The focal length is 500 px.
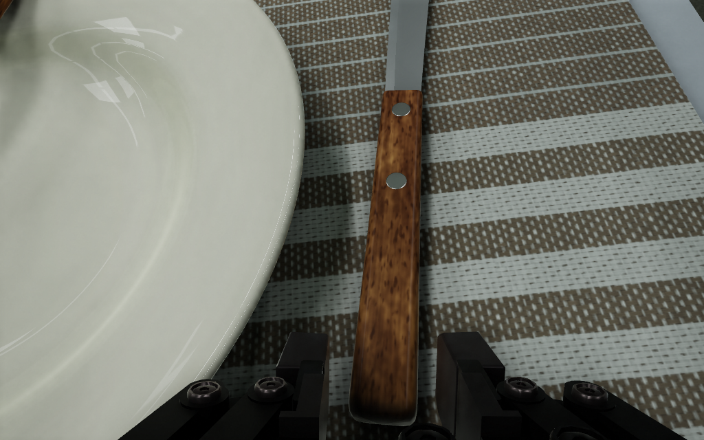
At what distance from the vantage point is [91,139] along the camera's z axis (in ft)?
0.557

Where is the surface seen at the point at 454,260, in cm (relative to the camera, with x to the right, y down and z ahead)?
(2.8, 1.1, 13.5)

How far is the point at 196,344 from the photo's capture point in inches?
3.95

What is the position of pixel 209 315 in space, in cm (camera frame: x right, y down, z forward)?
(-3.0, 2.0, 10.4)

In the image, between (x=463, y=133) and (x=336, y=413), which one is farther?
(x=463, y=133)

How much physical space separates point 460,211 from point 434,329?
0.036 meters

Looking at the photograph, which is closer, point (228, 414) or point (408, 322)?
point (228, 414)

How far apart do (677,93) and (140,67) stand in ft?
0.574

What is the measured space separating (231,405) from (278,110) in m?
0.078

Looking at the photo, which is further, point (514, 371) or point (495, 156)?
point (495, 156)

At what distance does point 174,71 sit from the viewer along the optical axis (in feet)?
0.523

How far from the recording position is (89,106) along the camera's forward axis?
0.178 meters

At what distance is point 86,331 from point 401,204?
0.287 feet

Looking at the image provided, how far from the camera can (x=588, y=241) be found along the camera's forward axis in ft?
0.439

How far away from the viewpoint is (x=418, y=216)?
5.24 inches

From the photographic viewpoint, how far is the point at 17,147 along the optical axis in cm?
17.2

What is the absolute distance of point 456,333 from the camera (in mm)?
101
